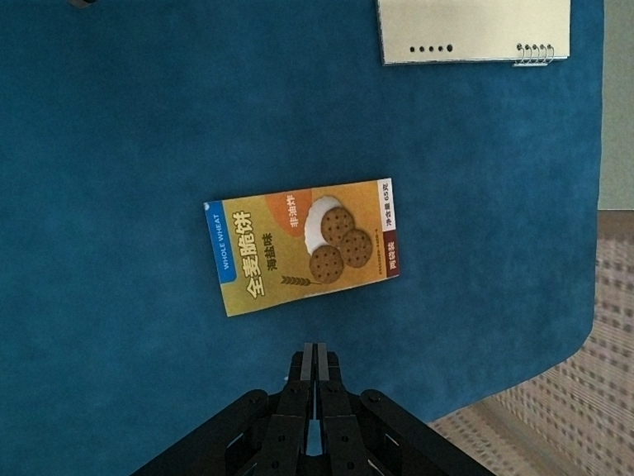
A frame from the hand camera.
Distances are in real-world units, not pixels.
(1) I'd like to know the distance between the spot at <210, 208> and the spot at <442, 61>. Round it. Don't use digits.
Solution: Ten inches
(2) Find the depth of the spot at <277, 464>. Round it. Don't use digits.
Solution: Three inches
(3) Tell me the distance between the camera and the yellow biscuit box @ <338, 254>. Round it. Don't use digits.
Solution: Eight inches
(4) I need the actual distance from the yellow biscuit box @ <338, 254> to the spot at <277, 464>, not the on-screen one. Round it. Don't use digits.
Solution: Six inches
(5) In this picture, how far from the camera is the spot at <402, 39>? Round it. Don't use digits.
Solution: Eight inches
